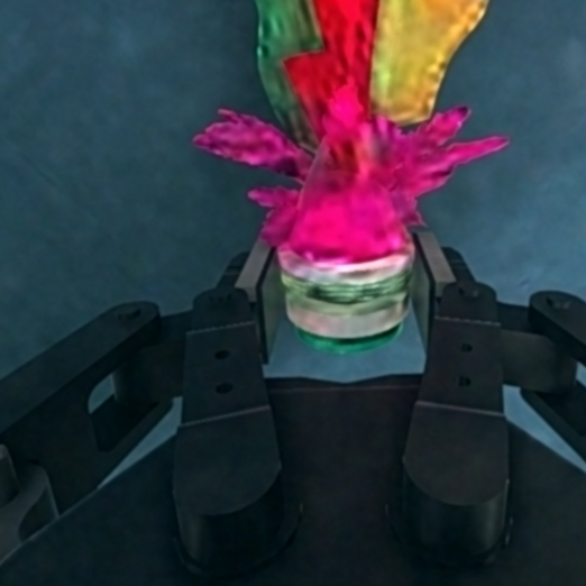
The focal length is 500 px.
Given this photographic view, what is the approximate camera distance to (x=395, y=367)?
254 millimetres

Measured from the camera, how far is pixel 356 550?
61mm

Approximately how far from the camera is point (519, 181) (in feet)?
0.657

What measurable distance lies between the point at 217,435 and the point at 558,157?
19.1cm

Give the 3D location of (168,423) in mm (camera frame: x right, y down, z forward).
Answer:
(-61, 65, 285)

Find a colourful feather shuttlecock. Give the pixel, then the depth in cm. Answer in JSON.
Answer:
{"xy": [347, 81], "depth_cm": 12.5}

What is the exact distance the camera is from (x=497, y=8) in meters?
0.169

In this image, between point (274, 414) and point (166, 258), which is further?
point (166, 258)

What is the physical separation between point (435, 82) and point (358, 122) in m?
0.024

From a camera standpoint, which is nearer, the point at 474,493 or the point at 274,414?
the point at 474,493

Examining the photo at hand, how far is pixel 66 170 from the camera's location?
223 millimetres

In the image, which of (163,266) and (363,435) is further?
(163,266)

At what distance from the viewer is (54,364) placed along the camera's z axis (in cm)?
9.9

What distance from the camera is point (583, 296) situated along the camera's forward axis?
0.223 meters

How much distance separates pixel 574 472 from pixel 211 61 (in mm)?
186

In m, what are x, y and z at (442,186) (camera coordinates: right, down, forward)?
(0.067, -0.047, 0.206)

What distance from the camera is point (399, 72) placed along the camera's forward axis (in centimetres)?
11.8

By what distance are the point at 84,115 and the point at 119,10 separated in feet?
0.147
